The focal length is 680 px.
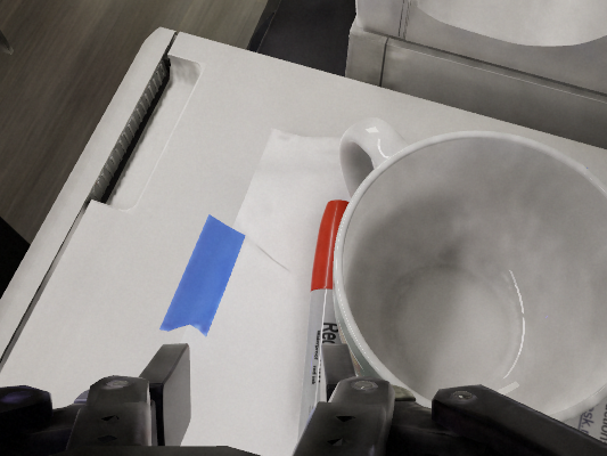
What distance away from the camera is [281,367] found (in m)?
0.336

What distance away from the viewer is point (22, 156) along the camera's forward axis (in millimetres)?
1529

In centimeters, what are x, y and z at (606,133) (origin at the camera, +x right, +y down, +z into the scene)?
(17.5, -5.4, 39.8)

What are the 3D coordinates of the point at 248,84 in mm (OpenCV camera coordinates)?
(-32, -84, 403)

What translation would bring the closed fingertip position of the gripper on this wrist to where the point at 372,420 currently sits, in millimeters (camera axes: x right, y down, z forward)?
(23, -10, -77)

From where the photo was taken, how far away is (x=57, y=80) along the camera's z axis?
1.611 m

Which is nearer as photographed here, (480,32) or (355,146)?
(355,146)

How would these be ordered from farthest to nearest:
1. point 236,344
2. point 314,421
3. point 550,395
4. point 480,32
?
point 480,32, point 236,344, point 550,395, point 314,421

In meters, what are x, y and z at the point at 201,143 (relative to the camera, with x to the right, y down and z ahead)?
(-0.058, -0.048, 0.388)

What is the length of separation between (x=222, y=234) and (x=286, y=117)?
0.262ft

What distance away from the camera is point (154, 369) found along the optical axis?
15.6cm

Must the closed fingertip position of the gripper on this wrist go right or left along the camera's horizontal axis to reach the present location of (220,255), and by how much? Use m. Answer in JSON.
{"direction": "left", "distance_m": 0.031}

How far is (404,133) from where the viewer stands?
388 millimetres

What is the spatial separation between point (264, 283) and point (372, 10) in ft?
0.531

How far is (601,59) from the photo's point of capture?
35.2 cm

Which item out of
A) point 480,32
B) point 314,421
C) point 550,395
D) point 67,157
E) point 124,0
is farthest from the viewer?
point 124,0

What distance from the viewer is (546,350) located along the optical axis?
0.320 metres

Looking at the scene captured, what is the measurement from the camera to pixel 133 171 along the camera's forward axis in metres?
0.401

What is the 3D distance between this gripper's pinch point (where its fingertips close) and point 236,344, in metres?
0.160

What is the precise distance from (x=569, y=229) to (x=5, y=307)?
0.922ft

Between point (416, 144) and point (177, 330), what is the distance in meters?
0.154

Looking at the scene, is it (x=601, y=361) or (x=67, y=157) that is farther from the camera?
(x=67, y=157)

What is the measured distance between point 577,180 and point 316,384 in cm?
14.4

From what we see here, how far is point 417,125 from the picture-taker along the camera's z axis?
0.389m

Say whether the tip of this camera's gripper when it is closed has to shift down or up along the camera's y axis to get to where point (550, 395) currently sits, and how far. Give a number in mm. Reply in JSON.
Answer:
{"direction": "down", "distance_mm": 32}

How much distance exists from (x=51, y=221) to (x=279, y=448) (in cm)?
17.5

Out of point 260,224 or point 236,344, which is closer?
point 236,344
